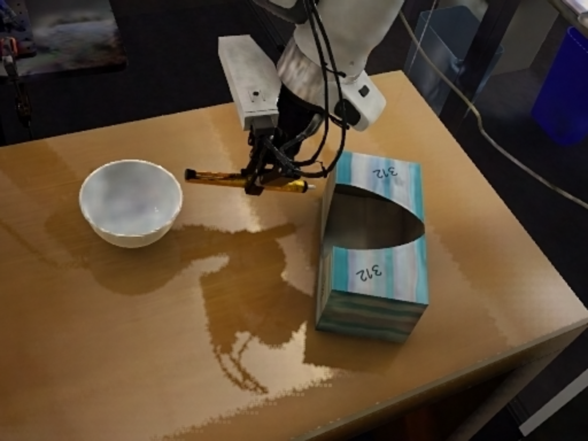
In three-dimensional space, how far apart are the bowl seen at (120,206) and the striped cardboard box seen at (395,295)?
A: 55.6 centimeters
B: 18.7 centimeters
C: 26.9 centimeters
D: 38.7 centimeters
Answer:
D
In three-dimensional space, how far apart are the gold desoldering pump seen at (240,178) and the spot at (69,432)?
A: 36.3 centimeters
B: 23.2 centimeters
Answer:
A
In three-dimensional space, how far apart are the spot at (105,102) and the spot at (494,400)?
A: 42.9 centimeters
B: 157.7 centimeters
C: 82.2 centimeters
Answer:
B
In three-dimensional space, how far apart are the spot at (325,306) and the spot at (132,90)?
A: 161.4 centimeters
B: 258.3 centimeters
C: 413.3 centimeters
D: 100.8 centimeters
Answer:
A
